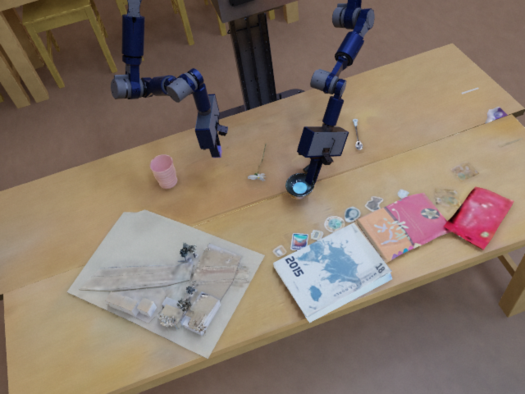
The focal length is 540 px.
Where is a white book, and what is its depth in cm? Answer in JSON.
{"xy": [341, 265], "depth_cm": 156.0}
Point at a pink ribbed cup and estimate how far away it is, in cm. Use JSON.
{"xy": [163, 176], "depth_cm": 178.4}
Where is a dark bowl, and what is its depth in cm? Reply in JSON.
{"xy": [295, 189], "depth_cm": 171.6}
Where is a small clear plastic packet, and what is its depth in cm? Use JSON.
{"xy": [467, 169], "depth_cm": 174.8}
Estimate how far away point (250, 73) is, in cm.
230.0
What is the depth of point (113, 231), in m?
1.760
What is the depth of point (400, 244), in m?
1.596
